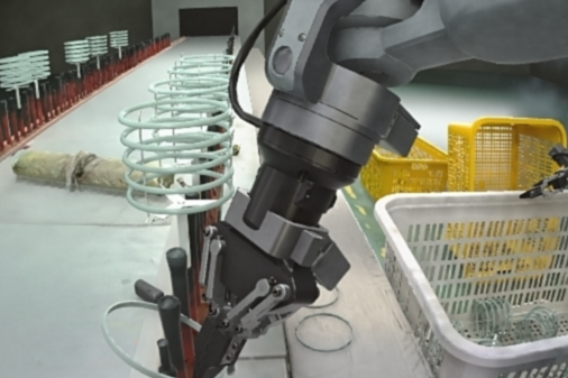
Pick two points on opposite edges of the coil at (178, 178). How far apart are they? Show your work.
Physical span ≈ 10.3 cm
Edges: (124, 180), (232, 178)
Apparent span = √((232 − 124)² + (180 − 178)²) = 108 px
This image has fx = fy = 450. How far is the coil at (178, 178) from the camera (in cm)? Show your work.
Depth = focal length × physical span / apparent span = 450 × 10.3 / 108 = 42.9 cm
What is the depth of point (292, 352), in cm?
75.3
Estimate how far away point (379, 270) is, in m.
0.982
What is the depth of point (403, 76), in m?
0.255
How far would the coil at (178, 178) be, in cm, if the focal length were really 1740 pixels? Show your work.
Depth = focal length × physical span / apparent span = 1740 × 10.3 / 108 = 165.9 cm
